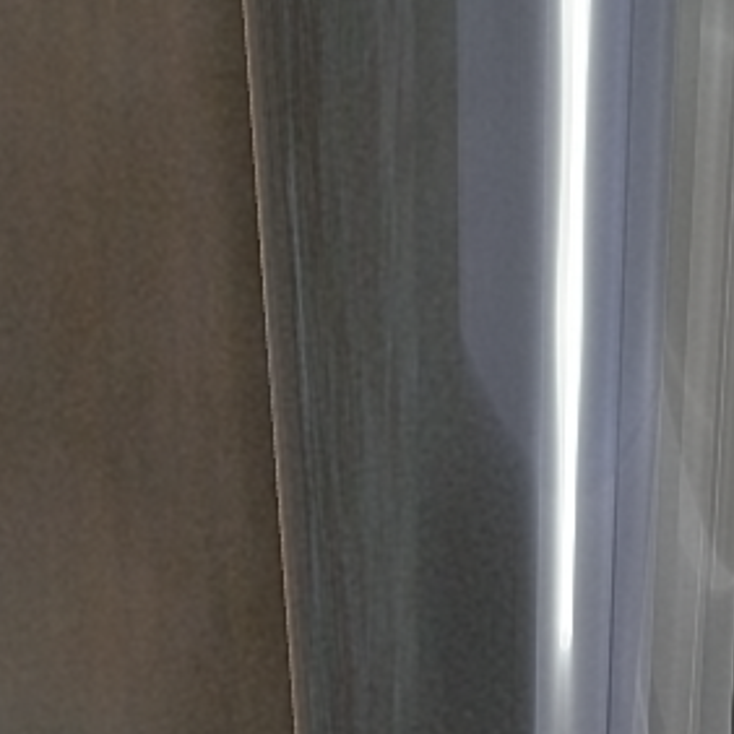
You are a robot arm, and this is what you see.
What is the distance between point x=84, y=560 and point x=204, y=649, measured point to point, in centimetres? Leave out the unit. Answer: 2.0
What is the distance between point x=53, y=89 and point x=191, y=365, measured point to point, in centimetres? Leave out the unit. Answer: 3.7
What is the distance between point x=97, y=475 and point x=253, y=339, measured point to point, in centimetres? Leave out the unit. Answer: 2.9
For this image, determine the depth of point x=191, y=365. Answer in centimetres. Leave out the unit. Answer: 18.6
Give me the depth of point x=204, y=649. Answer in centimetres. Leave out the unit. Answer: 19.9
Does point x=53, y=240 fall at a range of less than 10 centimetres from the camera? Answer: Nope.
